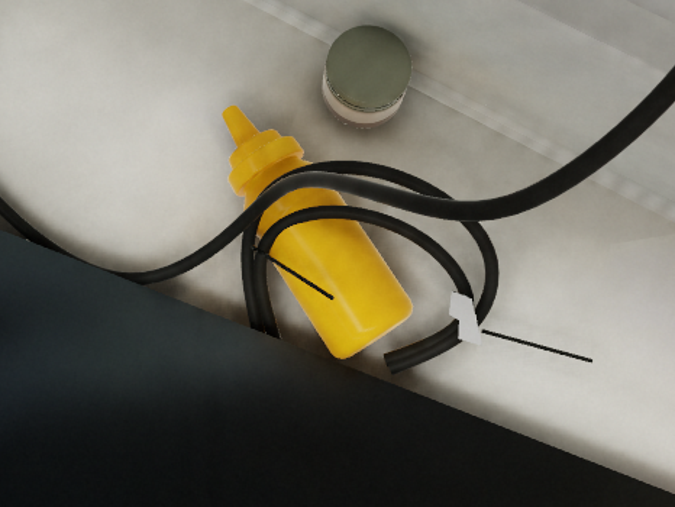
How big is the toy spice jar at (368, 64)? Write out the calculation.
Real size ≈ 4.4 cm
Edge pixels: (349, 125), (381, 27)
Size in the image = √((381 − 349)² + (125 − 27)²) = 103 px
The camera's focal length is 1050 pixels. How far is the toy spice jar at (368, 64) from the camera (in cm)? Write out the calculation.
Depth = focal length × real size ÷ size in the image = 1050 × 4.4 ÷ 103 = 44.9 cm
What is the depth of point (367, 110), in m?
0.425
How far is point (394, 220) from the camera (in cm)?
39.4
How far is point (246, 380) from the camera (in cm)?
39.1
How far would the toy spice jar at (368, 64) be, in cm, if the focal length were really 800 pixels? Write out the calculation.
Depth = focal length × real size ÷ size in the image = 800 × 4.4 ÷ 103 = 34.2 cm
